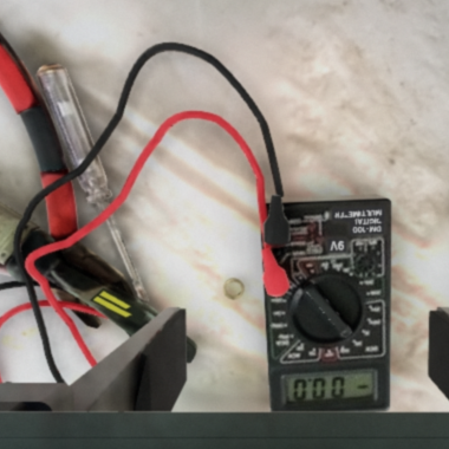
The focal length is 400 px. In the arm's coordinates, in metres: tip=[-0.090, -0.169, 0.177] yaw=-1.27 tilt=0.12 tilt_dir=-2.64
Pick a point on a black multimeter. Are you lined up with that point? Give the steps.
Black multimeter: at (306, 291)
Going straight down, the gripper lands at: (293, 273)
Error right in the image ≈ 0.007 m
Error up in the image ≈ -0.008 m
Image right, in the arm's axes = (cos(yaw), sin(yaw)) = (cos(-1.27), sin(-1.27)) = (0.296, -0.955)
Image up, in the arm's axes = (-sin(yaw), cos(yaw)) = (0.955, 0.296)
Move = error right × image right + error up × image up = 0.007 × (0.296, -0.955) + (-0.008) × (0.955, 0.296) = (-0.006, -0.009) m
Target = tip + move = (-0.090, -0.169) + (-0.006, -0.009) = (-0.096, -0.178) m
Distance to move = √((-0.006)² + (-0.009)²) = 0.011 m
Lined up (within 0.02 m)? 0.011 < 0.02, so yes
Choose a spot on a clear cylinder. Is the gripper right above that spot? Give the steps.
Clear cylinder: at (71, 134)
Going straight down, the gripper lands at: (293, 273)
Error right in the image ≈ -0.114 m
Error up in the image ≈ 0.072 m
Image right, in the arm's axes = (cos(yaw), sin(yaw)) = (cos(-1.27), sin(-1.27)) = (0.296, -0.955)
Image up, in the arm's axes = (-sin(yaw), cos(yaw)) = (0.955, 0.296)
Move = error right × image right + error up × image up = -0.114 × (0.296, -0.955) + 0.072 × (0.955, 0.296) = (0.035, 0.130) m
Target = tip + move = (-0.090, -0.169) + (0.035, 0.130) = (-0.055, -0.039) m
Distance to move = √(0.035² + 0.130²) = 0.135 m
Lined up (within 0.02 m)? 0.135 ≥ 0.02, so no
